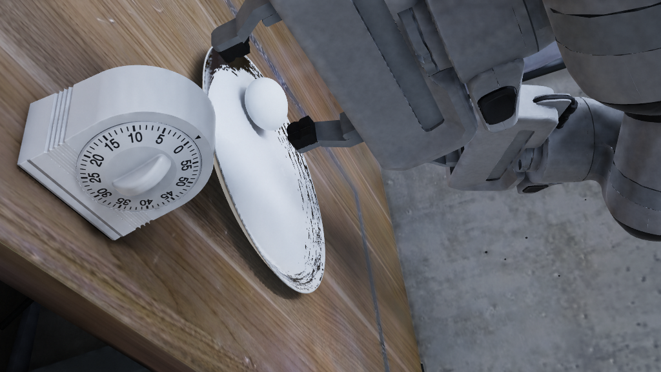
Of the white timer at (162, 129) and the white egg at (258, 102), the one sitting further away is the white egg.
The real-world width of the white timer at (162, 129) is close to 0.099 m.
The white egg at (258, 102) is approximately 0.044 m in width.
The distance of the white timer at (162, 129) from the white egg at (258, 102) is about 0.337 m.
